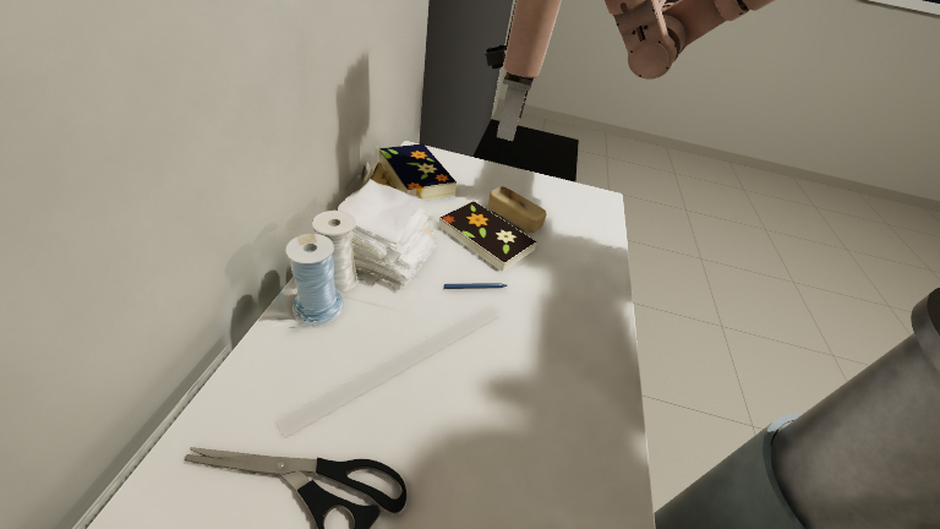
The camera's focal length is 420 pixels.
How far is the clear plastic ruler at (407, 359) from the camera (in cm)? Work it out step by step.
Real span ~ 30.9 cm
Edges: (279, 428), (499, 310)
Span in pixels = sqrt((499 - 279)**2 + (428 - 310)**2) = 250 px
Depth = focal length * real span / span in pixels = 420 * 30.9 / 250 = 51.9 cm
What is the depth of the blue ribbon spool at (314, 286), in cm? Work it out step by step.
Real span ~ 11.9 cm
Edges: (312, 234), (316, 324)
Span in pixels = sqrt((316 - 312)**2 + (324 - 234)**2) = 90 px
Depth = focal length * real span / span in pixels = 420 * 11.9 / 90 = 55.5 cm
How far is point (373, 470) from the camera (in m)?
0.421
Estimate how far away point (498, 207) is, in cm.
77.3
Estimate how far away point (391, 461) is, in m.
0.431
